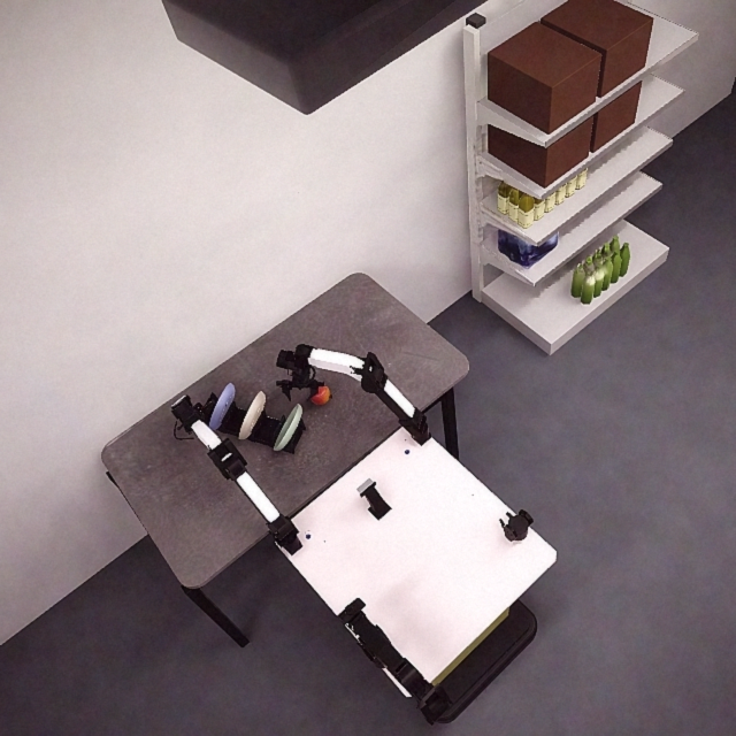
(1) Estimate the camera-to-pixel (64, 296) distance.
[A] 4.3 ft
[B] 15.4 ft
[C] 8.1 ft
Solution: C
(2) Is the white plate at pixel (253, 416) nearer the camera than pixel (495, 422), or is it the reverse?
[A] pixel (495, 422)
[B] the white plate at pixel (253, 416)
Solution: B
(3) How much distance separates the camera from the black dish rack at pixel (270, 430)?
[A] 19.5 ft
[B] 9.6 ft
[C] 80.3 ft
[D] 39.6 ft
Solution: B
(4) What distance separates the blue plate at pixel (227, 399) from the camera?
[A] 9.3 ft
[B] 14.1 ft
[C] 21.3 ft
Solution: A
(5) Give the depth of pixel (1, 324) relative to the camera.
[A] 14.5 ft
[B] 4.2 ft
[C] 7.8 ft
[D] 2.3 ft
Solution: C
